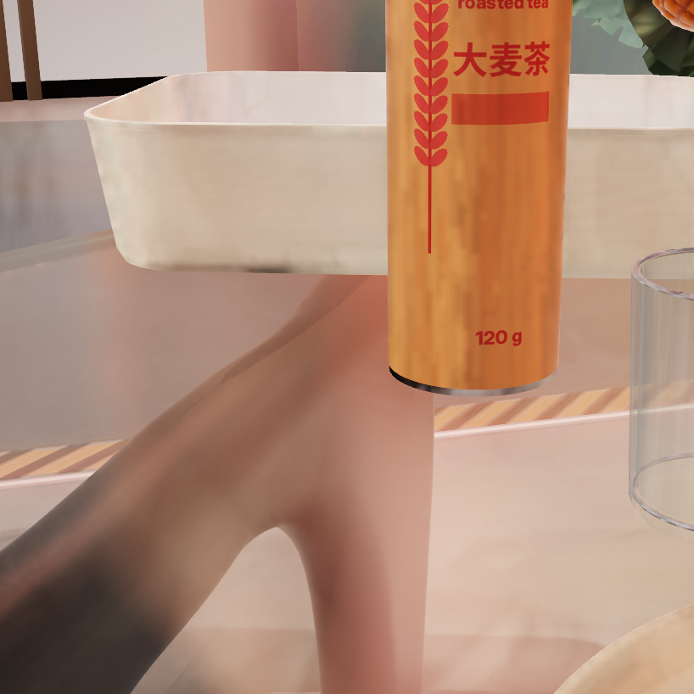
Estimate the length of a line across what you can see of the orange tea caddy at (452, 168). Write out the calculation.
Physical size ≈ 6.4 cm
Endpoints: (387, 168), (565, 168)
Size in the image = 565 - 387 = 178 px
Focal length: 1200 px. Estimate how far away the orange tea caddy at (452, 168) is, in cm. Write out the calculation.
Distance from the camera = focal length * physical size / size in the image = 1200 * 6.4 / 178 = 43.1 cm
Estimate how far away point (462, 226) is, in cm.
41.5
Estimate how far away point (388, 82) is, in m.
0.422
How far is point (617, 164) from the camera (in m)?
0.559
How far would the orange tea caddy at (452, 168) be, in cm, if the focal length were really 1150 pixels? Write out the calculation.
Distance from the camera = focal length * physical size / size in the image = 1150 * 6.4 / 178 = 41.3 cm
